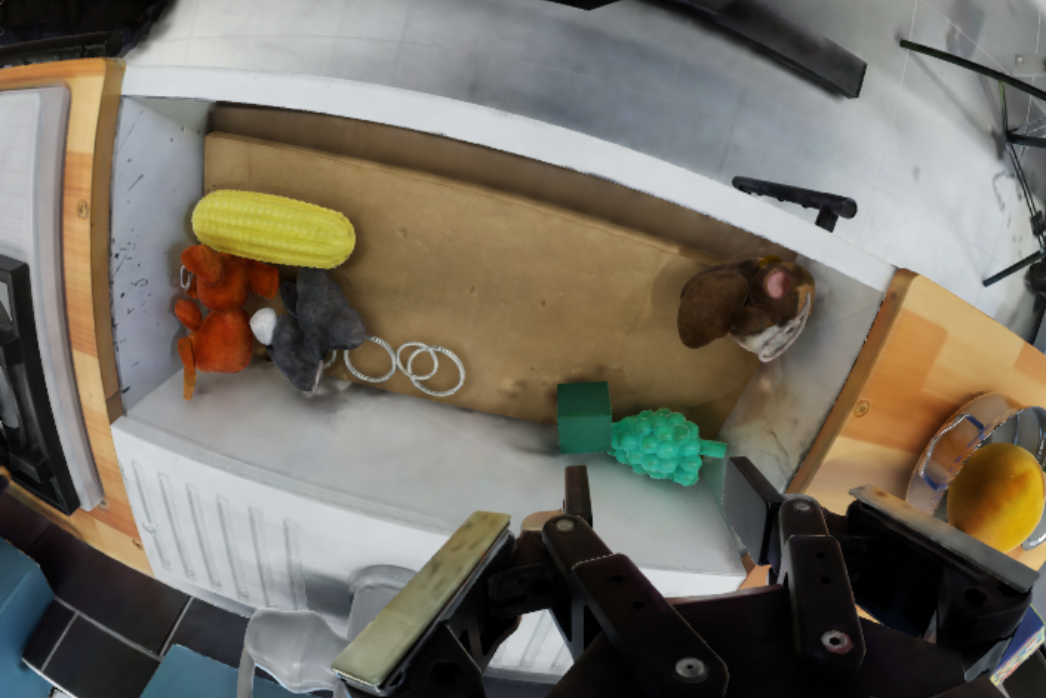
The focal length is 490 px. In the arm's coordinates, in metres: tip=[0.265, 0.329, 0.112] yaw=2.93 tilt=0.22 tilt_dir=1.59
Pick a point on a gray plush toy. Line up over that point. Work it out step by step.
Gray plush toy: pixel (338, 332)
Where the gripper would land: (610, 351)
Gap right in the picture ≈ -0.137 m
Gap up in the picture ≈ 0.031 m
Picture right, in the arm's axes = (cos(yaw), sin(yaw)) = (cos(2.93), sin(2.93)) = (-0.978, 0.210)
Picture up, in the arm's axes = (-sin(yaw), cos(yaw)) = (-0.210, -0.978)
Move = gap right · picture right + gap up · picture up = -0.137 · (-0.978, 0.210) + 0.031 · (-0.210, -0.978) = (0.127, -0.059) m
Goal = tip + move = (0.265, 0.329) + (0.127, -0.059) = (0.392, 0.270) m
Length of the move = √(0.127² + (-0.059)²) = 0.140 m
Already lined up (within 0.02 m)? 0.140 ≥ 0.02, so no
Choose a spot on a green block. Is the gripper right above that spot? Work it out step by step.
Green block: pixel (587, 408)
Where the gripper would land: (610, 351)
Gap right in the picture ≈ -0.014 m
Gap up in the picture ≈ -0.025 m
Picture right, in the arm's axes = (cos(yaw), sin(yaw)) = (cos(2.93), sin(2.93)) = (-0.978, 0.210)
Picture up, in the arm's axes = (-sin(yaw), cos(yaw)) = (-0.210, -0.978)
Move = gap right · picture right + gap up · picture up = -0.014 · (-0.978, 0.210) + (-0.025) · (-0.210, -0.978) = (0.019, 0.022) m
Goal = tip + move = (0.265, 0.329) + (0.019, 0.022) = (0.284, 0.351) m
Length of the move = √(0.019² + 0.022²) = 0.029 m
Lined up (within 0.02 m)? 0.029 ≥ 0.02, so no
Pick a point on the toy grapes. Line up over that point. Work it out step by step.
Toy grapes: pixel (665, 449)
Where the gripper would land: (610, 351)
Gap right in the picture ≈ 0.027 m
Gap up in the picture ≈ -0.046 m
Picture right, in the arm's axes = (cos(yaw), sin(yaw)) = (cos(2.93), sin(2.93)) = (-0.978, 0.210)
Picture up, in the arm's axes = (-sin(yaw), cos(yaw)) = (-0.210, -0.978)
Move = gap right · picture right + gap up · picture up = 0.027 · (-0.978, 0.210) + (-0.046) · (-0.210, -0.978) = (-0.017, 0.051) m
Goal = tip + move = (0.265, 0.329) + (-0.017, 0.051) = (0.248, 0.380) m
Length of the move = √((-0.017)² + 0.051²) = 0.054 m
Already lined up (within 0.02 m)? 0.054 ≥ 0.02, so no
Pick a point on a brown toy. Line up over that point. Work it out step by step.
Brown toy: pixel (735, 300)
Where the gripper would land: (610, 351)
Gap right in the picture ≈ 0.050 m
Gap up in the picture ≈ 0.043 m
Picture right, in the arm's axes = (cos(yaw), sin(yaw)) = (cos(2.93), sin(2.93)) = (-0.978, 0.210)
Picture up, in the arm's axes = (-sin(yaw), cos(yaw)) = (-0.210, -0.978)
Move = gap right · picture right + gap up · picture up = 0.050 · (-0.978, 0.210) + 0.043 · (-0.210, -0.978) = (-0.058, -0.032) m
Goal = tip + move = (0.265, 0.329) + (-0.058, -0.032) = (0.207, 0.297) m
Length of the move = √((-0.058)² + (-0.032)²) = 0.066 m
Already lined up (within 0.02 m)? 0.066 ≥ 0.02, so no
